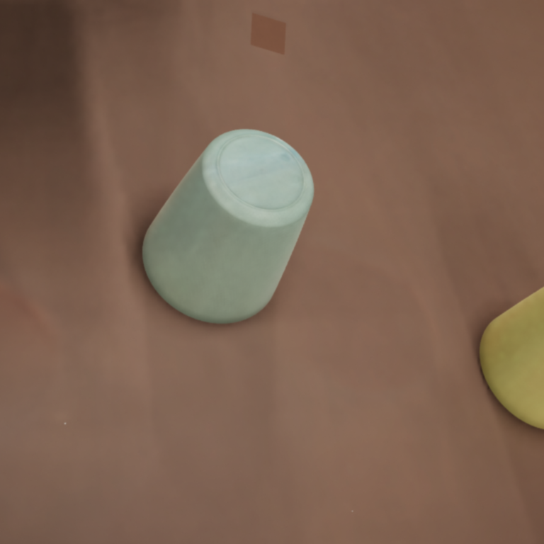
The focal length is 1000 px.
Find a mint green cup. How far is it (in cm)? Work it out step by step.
Pixel: (237, 242)
Edges: (178, 310), (288, 144)
Apparent size = √((288 - 178)² + (310 - 144)²) = 199 px
Physical size ≈ 10.4 cm
Depth = focal length × physical size / apparent size = 1000 × 10.4 / 199 = 52.3 cm
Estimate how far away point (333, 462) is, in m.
0.511
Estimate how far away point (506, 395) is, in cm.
56.3
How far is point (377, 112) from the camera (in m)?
0.654
